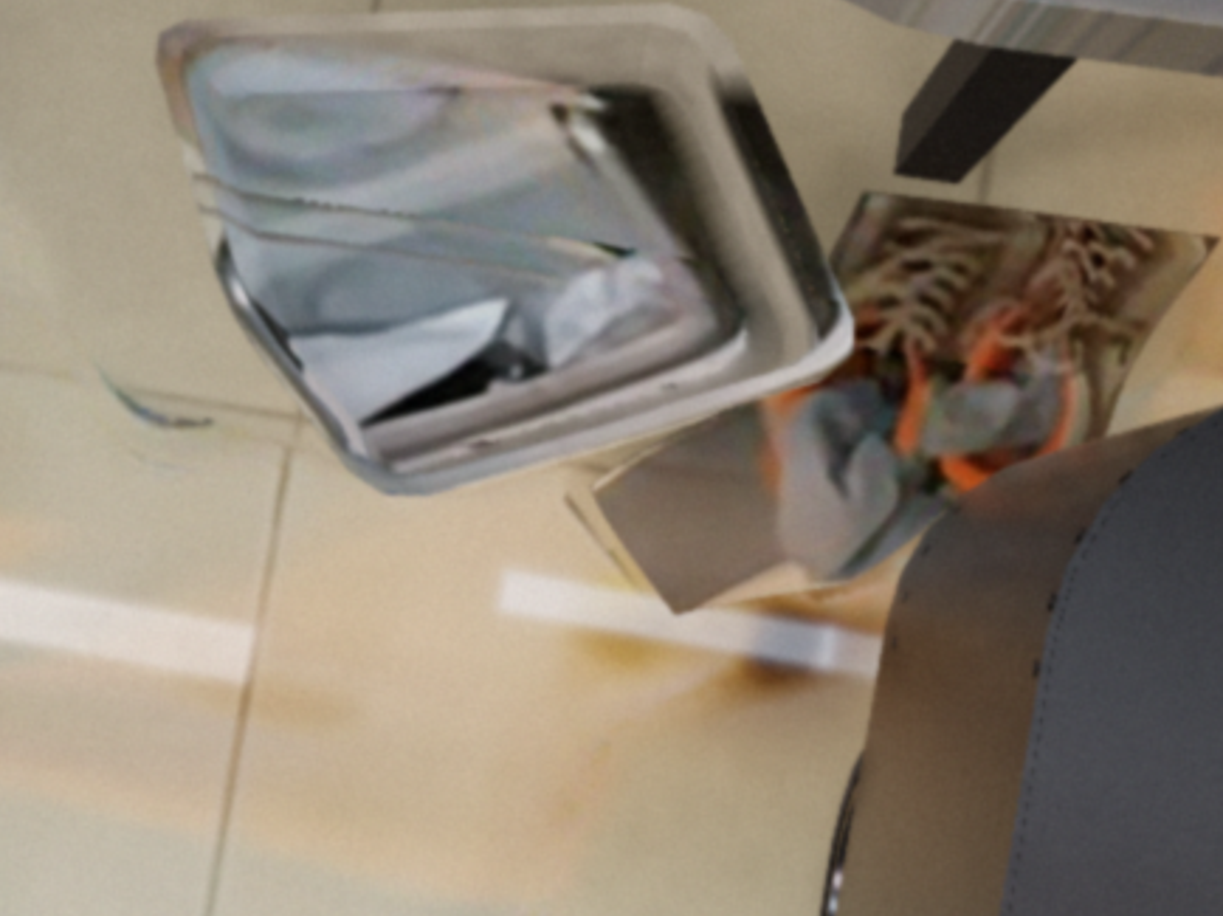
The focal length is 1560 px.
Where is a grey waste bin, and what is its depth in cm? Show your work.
Location: (415, 238)
Edges: (219, 286), (768, 125)
Apparent span = sqrt((768 - 219)^2 + (286 - 125)^2) = 572 px
Physical span ≈ 24.7 cm
Distance from the camera = focal length * physical span / apparent span = 1560 * 24.7 / 572 = 67.4 cm
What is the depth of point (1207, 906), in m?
0.531
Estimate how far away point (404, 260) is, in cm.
73.4
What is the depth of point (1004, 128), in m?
0.857
